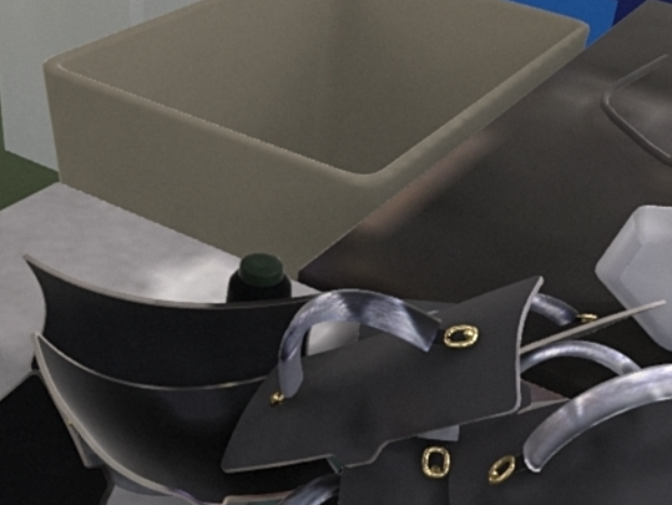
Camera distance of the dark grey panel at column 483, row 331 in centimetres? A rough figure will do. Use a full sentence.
The depth of the dark grey panel at column 483, row 331 is 69 centimetres.
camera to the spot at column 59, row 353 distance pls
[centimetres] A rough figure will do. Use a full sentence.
The spot at column 59, row 353 has a depth from the camera of 75 centimetres.
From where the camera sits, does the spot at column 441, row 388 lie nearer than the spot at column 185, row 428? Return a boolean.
True
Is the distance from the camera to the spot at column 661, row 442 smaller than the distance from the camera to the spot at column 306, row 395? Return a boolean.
True
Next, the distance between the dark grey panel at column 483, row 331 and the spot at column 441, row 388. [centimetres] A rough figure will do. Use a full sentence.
The dark grey panel at column 483, row 331 and the spot at column 441, row 388 sit about 5 centimetres from each other.
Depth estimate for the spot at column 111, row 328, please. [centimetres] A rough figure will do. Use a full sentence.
The spot at column 111, row 328 sits 86 centimetres from the camera.
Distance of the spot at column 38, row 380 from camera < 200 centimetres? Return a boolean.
True
